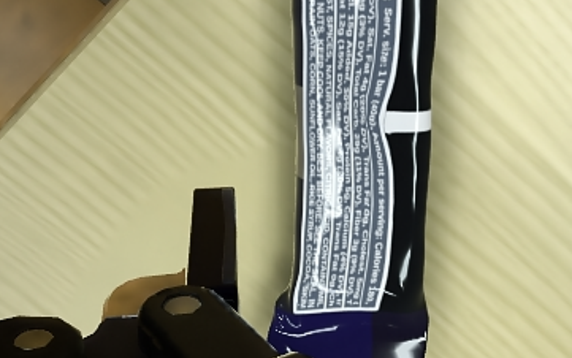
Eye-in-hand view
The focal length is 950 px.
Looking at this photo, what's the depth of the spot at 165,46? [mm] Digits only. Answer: 259
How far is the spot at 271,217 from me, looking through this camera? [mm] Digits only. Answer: 280
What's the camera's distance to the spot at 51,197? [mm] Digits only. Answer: 274
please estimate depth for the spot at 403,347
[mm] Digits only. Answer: 279
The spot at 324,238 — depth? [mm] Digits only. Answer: 263
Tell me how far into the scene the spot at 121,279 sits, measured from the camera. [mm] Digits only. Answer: 285
